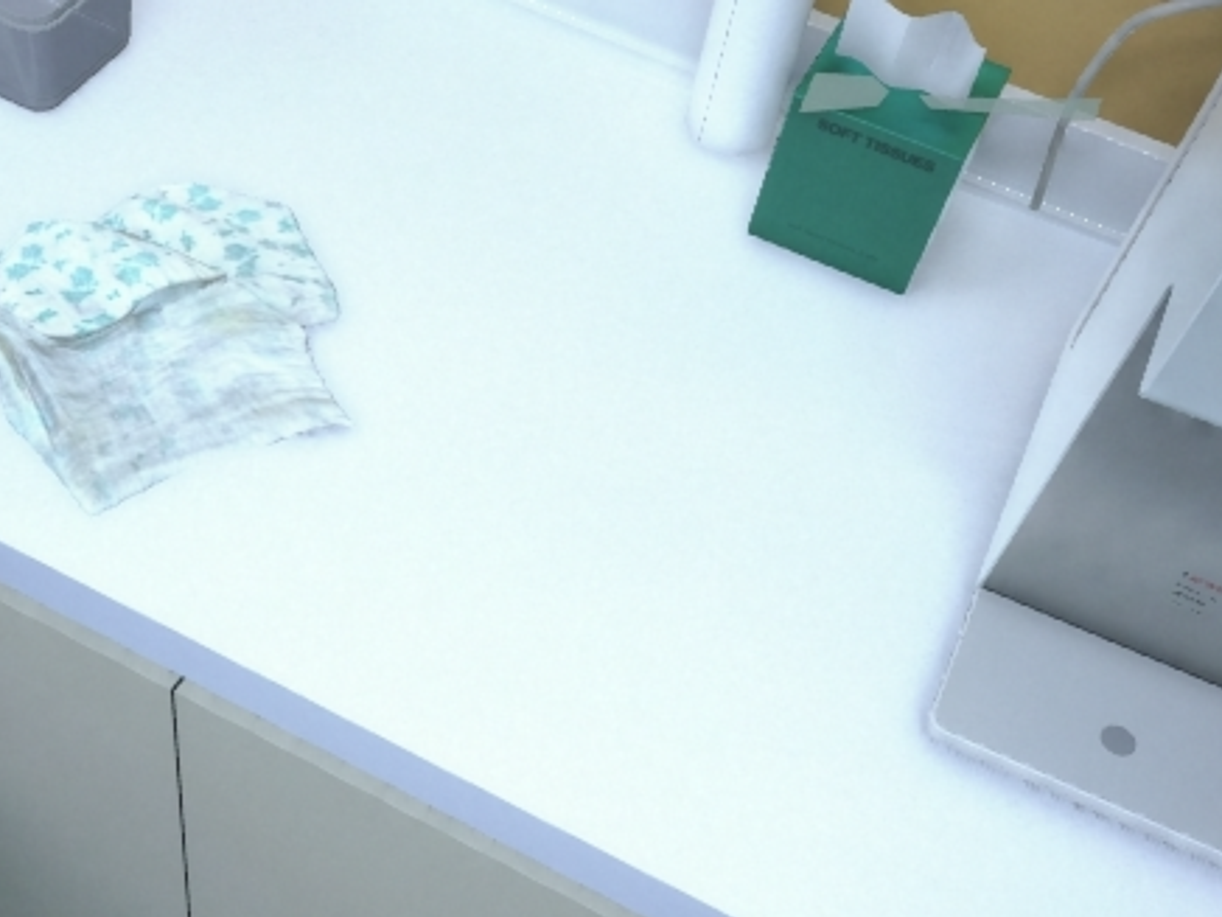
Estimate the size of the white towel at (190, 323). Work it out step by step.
True span: about 21.3 cm
Endpoints: (3, 390), (327, 276)
Apparent span = sqrt((327 - 3)^2 + (390 - 276)^2) = 343 px
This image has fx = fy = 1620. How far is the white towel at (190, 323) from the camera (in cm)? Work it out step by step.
Distance = focal length * true span / apparent span = 1620 * 21.3 / 343 = 100.6 cm
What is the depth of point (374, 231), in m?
1.04
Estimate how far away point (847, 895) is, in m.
0.80
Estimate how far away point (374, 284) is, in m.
1.01
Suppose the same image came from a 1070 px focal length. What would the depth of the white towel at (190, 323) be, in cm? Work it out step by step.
Distance = focal length * true span / apparent span = 1070 * 21.3 / 343 = 66.4 cm
